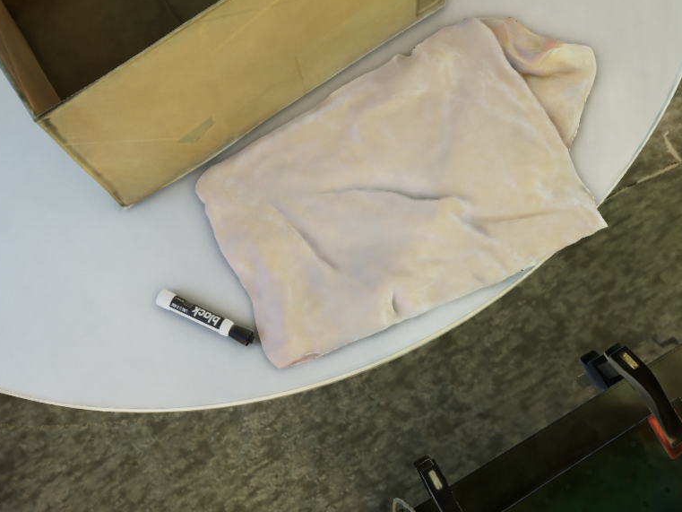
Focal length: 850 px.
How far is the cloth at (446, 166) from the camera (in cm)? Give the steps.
Physical size ≈ 44.5 cm
Endpoints: (232, 268), (586, 100)
Apparent size = √((586 - 232)² + (268 - 100)²) = 392 px
Distance = focal length × physical size / apparent size = 850 × 44.5 / 392 = 96.5 cm
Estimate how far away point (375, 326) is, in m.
0.92
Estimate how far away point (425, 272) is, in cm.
92.7
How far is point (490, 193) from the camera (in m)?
0.94
